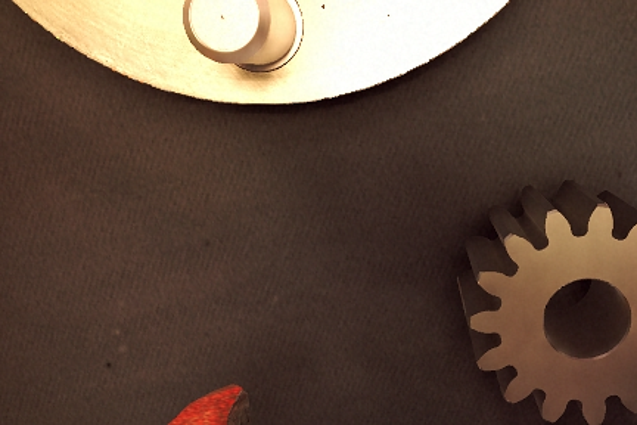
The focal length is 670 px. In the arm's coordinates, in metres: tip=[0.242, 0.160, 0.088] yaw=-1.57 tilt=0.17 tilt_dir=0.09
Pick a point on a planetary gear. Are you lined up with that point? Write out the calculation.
Planetary gear: at (533, 338)
Spot straight below the gripper: (446, 323)
Gap right in the image ≈ 0.014 m
Gap up in the image ≈ 0.008 m (measured in the arm's xy plane; from this camera angle, the point appears below the landing spot)
Image right, in the arm's axes = (cos(yaw), sin(yaw)) = (cos(-1.57), sin(-1.57)) = (0.001, -1.000)
Image up, in the arm's axes = (-sin(yaw), cos(yaw)) = (1.000, 0.001)
Move = gap right · image right + gap up · image up = 0.014 · (0.001, -1.000) + 0.008 · (1.000, 0.001) = (0.008, -0.014) m
New position = tip + move = (0.242, 0.160) + (0.008, -0.014) = (0.250, 0.146) m
Length of the move = √(0.008² + (-0.014)²) = 0.016 m
Lined up (within 0.02 m)? 0.016 < 0.02, so yes
